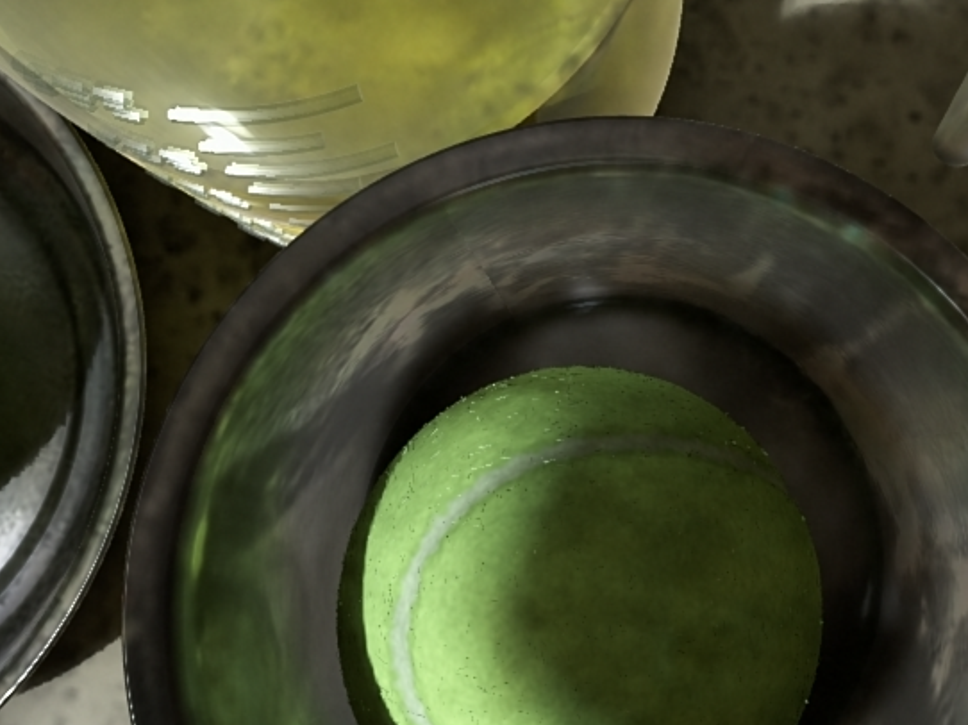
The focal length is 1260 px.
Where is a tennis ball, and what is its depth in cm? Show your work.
Pixel: (583, 527)
Opposite edges: (337, 617), (821, 617)
Size in the image = 821 − 337 = 484 px
Actual size ≈ 6.1 cm
Distance = focal length × actual size ÷ size in the image = 1260 × 6.1 ÷ 484 = 15.9 cm
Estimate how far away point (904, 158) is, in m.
0.222
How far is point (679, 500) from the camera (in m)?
0.152
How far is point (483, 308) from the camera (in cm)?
19.5
